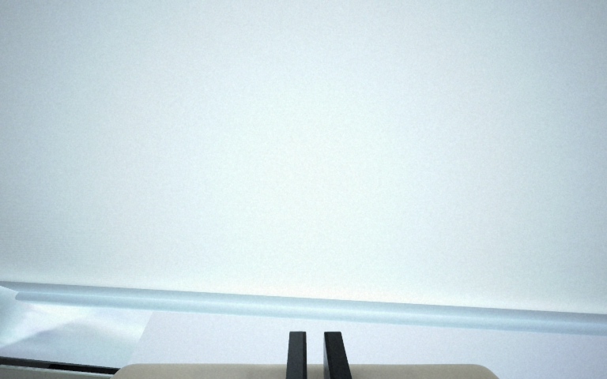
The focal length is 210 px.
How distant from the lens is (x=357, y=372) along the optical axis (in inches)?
4.14

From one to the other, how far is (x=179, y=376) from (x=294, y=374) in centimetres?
7.5

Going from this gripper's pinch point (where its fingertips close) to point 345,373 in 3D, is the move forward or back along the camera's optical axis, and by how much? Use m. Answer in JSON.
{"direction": "back", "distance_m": 0.020}

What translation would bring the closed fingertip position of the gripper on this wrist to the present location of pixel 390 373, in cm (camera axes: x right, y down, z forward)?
(3.7, 2.3, 1.7)

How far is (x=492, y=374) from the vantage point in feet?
0.34

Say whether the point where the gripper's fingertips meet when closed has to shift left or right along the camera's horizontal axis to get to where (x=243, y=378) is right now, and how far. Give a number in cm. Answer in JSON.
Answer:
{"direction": "left", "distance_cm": 3.3}

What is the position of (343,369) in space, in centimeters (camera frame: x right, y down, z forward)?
(1.3, 5.8, 6.8)

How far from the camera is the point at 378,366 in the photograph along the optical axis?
10.7 centimetres

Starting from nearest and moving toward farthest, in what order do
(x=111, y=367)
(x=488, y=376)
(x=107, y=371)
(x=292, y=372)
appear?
(x=292, y=372), (x=488, y=376), (x=111, y=367), (x=107, y=371)

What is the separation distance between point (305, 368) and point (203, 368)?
71 mm

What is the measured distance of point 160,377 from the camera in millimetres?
103

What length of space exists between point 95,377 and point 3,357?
0.17m

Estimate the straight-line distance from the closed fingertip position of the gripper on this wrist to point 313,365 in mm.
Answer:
34

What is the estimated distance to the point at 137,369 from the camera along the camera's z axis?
10.6 cm

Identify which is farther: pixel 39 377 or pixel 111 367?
pixel 111 367

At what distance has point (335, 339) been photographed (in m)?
0.08

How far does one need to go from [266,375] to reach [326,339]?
50 millimetres

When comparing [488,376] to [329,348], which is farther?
[488,376]

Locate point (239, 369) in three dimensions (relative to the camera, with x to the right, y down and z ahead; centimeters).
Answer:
(-3.2, 8.9, 10.6)

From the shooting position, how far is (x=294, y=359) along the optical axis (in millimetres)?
72

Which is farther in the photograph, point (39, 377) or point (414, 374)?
point (39, 377)

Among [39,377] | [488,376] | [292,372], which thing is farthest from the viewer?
[39,377]

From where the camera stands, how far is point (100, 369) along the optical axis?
509 mm

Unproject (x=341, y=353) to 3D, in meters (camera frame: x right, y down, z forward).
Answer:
(0.013, 0.057, 0.074)

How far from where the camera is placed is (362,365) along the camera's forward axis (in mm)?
109
